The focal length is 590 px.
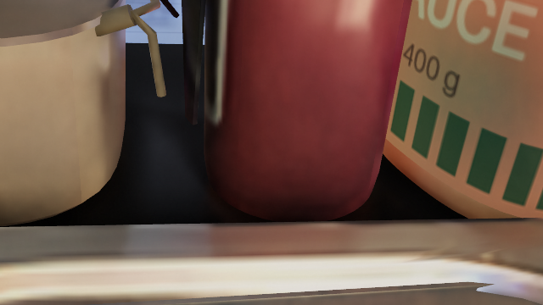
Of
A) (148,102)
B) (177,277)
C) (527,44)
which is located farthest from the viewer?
(148,102)

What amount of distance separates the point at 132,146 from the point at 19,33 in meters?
0.081

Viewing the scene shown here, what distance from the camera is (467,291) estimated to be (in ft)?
0.445

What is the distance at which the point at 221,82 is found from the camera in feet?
0.530

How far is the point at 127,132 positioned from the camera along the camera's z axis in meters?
0.222

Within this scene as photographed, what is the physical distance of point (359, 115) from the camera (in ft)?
0.523

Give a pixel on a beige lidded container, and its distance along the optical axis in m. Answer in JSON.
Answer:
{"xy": [81, 120], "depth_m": 0.162}

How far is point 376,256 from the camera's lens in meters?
0.141

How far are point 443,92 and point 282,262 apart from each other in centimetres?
7.9

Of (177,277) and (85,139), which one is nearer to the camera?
(177,277)

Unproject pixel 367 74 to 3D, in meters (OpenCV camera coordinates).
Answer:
(0.025, -0.020, 0.154)

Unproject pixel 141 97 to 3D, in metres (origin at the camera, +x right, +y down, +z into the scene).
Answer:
(-0.055, -0.023, 0.248)

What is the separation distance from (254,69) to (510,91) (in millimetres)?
70

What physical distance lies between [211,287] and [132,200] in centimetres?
6.6

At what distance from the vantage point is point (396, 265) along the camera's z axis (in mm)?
139

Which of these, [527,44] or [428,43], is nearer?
[527,44]

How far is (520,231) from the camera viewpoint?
15.5cm

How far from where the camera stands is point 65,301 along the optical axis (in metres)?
0.124
